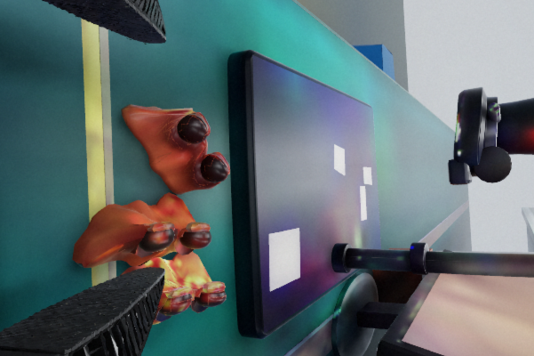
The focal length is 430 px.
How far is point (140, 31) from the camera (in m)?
0.164
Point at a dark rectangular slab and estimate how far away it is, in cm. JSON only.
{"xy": [330, 229], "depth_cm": 52.0}
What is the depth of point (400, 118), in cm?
102.6
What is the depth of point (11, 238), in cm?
20.6
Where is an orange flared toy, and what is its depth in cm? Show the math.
Location: (159, 131)
Endpoints: (158, 107), (204, 189)
Apparent span = sqrt((204 - 158)^2 + (189 - 107)^2) = 94 px
Actual span: about 6.3 cm
Distance from the camera = focal length * actual span / apparent span = 430 * 6.3 / 94 = 28.8 cm
